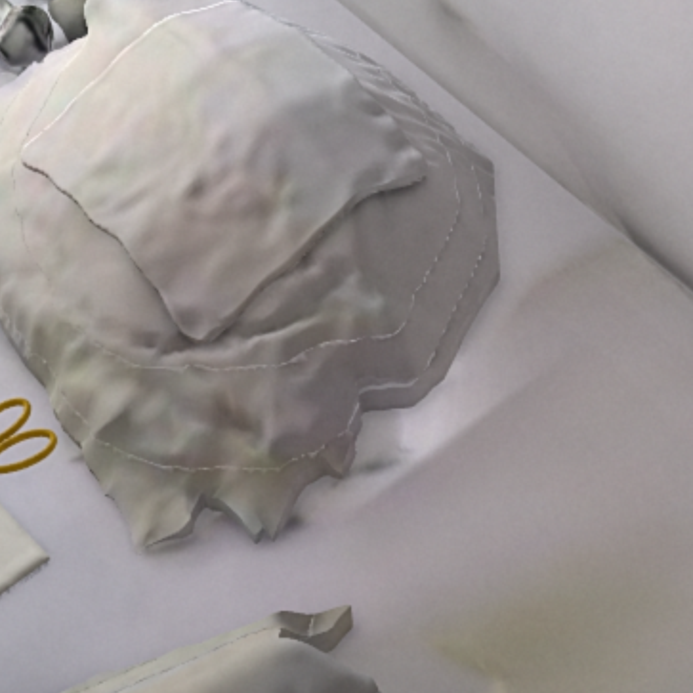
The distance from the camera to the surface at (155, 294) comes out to 2.4 m.
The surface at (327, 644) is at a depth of 2.2 m.
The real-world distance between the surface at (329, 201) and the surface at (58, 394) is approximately 0.4 m.
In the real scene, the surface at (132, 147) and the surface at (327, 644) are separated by 0.7 m, point to point.
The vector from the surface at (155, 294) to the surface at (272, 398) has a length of 0.2 m.
